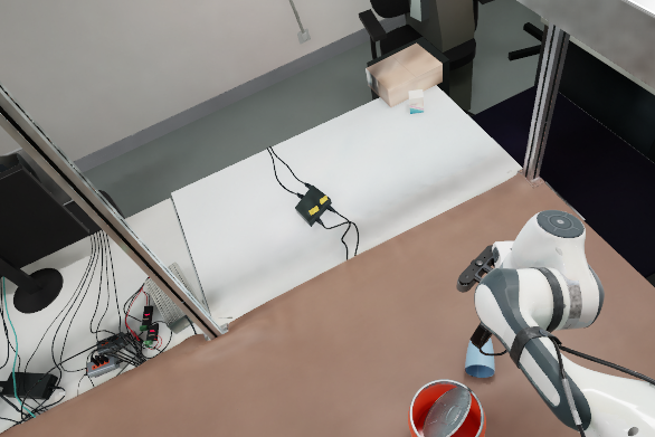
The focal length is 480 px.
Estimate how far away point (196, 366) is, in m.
1.529
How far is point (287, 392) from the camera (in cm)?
142.2
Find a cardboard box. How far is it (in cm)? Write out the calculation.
Location: (402, 77)
Edges: (374, 90), (436, 59)
Span in pixels = sqrt((436 - 374)**2 + (90 - 59)**2) = 69 px
True span ~ 28.7 cm
Depth = focal length * true span / span in pixels = 480 * 28.7 / 69 = 199.7 cm
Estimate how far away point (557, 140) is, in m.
2.064
